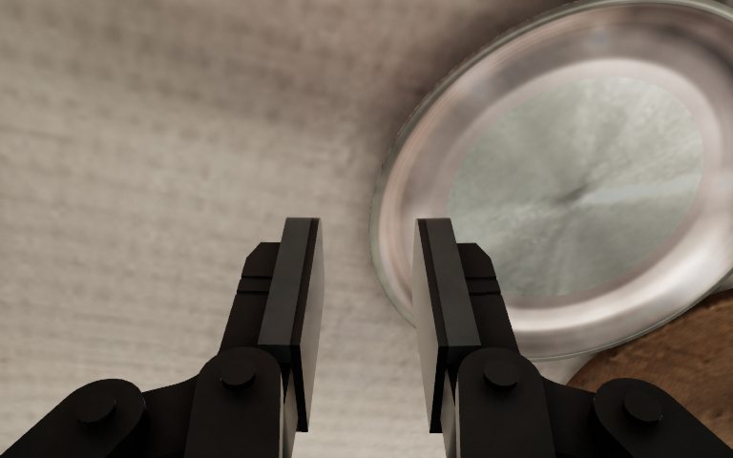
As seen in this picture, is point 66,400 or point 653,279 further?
point 653,279

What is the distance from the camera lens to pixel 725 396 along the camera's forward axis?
27.8 cm

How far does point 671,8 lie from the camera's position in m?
0.16

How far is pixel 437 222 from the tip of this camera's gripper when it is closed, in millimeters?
18

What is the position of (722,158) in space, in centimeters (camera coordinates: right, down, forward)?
(11.8, -2.3, 20.2)

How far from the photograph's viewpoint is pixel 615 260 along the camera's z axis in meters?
0.23

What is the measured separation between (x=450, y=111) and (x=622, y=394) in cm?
11.0

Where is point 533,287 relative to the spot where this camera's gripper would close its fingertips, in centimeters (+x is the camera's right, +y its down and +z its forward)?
(6.2, 1.3, 10.4)

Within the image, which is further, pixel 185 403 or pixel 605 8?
pixel 605 8

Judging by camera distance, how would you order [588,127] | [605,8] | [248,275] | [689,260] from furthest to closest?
[689,260], [588,127], [605,8], [248,275]

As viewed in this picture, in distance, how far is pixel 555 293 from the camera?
231mm

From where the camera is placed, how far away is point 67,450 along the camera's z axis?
7.7 cm

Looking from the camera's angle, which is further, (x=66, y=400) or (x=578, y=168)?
(x=578, y=168)

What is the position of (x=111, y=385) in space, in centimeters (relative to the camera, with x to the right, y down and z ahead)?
(-3.6, 2.2, 8.6)

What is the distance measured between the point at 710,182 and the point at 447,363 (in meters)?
0.16

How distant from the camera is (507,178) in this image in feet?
0.65

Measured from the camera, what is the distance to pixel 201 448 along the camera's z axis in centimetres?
7.8

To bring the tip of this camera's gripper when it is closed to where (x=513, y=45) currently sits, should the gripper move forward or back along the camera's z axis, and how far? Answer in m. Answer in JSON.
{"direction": "forward", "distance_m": 0.039}

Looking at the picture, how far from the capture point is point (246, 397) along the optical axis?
8.4cm

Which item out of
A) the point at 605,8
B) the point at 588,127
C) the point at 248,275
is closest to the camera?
the point at 248,275

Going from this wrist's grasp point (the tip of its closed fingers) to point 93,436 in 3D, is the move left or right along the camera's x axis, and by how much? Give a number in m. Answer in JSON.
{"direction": "left", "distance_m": 0.036}

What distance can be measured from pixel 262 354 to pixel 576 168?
143 millimetres

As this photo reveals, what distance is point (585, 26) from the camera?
0.17m

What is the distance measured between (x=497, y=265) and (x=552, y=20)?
3.60 inches

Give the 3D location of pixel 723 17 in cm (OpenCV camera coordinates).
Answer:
(9.6, -5.7, 16.3)

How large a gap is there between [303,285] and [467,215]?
0.364 ft
